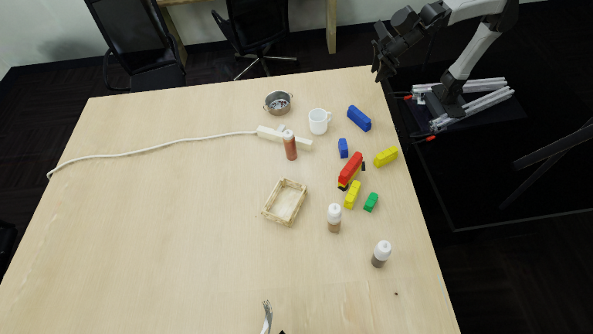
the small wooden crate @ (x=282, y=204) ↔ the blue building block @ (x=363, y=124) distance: 0.49 m
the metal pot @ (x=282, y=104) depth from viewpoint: 1.44 m
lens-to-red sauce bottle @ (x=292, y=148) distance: 1.18 m
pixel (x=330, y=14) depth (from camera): 2.48 m
